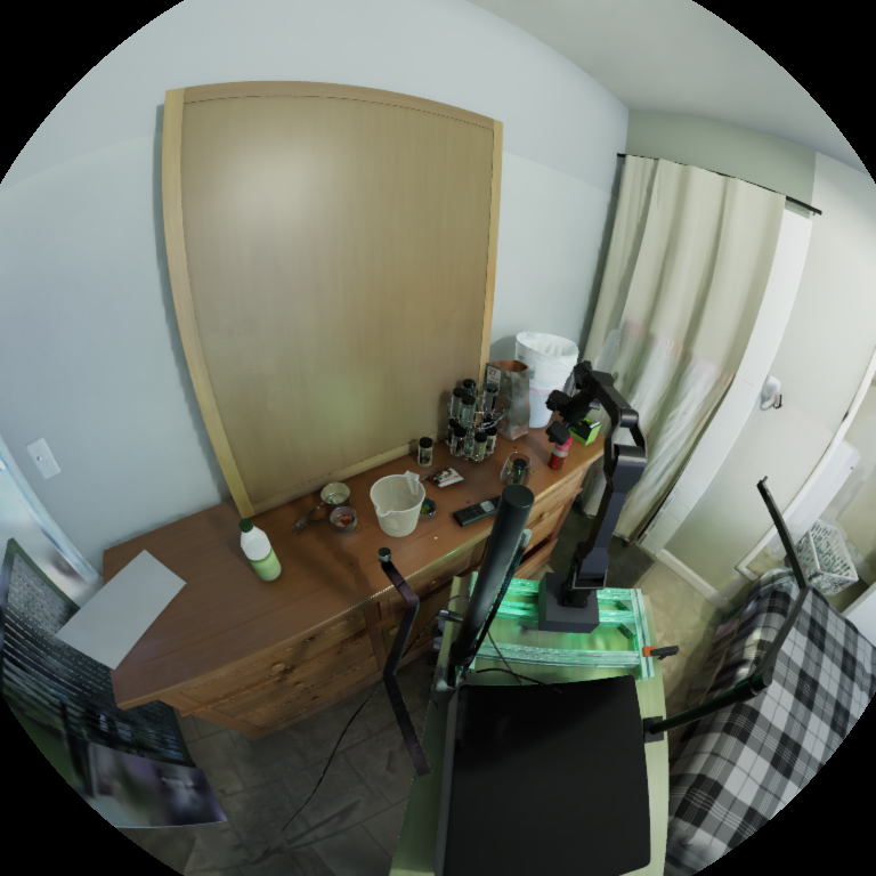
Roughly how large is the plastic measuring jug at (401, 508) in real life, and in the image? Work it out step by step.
Actual size ≈ 15.7 cm
Edge pixels: (391, 475), (410, 533)
Apparent size = √((410 − 391)² + (533 − 475)²) = 61 px
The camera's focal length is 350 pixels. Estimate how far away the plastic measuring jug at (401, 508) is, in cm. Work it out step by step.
Distance from the camera = focal length × actual size / apparent size = 350 × 15.7 / 61 = 90.1 cm
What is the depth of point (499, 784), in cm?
35.8
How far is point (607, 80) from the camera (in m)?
0.80
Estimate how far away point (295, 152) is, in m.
0.52
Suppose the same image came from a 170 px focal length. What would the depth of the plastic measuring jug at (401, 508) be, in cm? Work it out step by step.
Distance from the camera = focal length × actual size / apparent size = 170 × 15.7 / 61 = 43.8 cm
